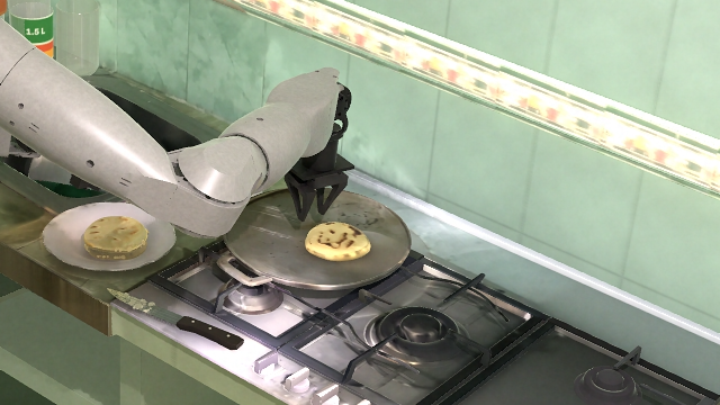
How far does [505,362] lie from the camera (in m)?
2.340

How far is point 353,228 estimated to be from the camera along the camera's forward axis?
2550mm

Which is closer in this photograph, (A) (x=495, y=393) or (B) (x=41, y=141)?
(B) (x=41, y=141)

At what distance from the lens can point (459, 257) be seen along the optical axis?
2.607 metres

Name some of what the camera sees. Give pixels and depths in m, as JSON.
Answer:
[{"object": "yellow flatbread", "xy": [115, 231], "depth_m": 2.530}, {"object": "dark handled knife", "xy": [169, 316], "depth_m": 2.372}]

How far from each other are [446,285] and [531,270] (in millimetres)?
158

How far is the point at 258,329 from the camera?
236.5 cm

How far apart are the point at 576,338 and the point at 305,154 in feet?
1.752

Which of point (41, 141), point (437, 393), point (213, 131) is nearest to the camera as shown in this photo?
point (41, 141)

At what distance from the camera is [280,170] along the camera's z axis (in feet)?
7.076

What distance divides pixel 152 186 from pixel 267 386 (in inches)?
16.74

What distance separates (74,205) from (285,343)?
0.550 m

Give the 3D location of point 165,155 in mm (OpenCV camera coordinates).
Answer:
(-254, -61, 1988)

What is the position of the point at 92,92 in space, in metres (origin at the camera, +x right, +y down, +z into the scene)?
(-0.349, -0.143, 1.981)

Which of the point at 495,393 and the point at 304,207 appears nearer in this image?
the point at 495,393

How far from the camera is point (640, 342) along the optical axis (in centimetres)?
242.3

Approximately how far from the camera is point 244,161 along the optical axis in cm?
204.3

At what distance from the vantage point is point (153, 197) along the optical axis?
198.2 centimetres
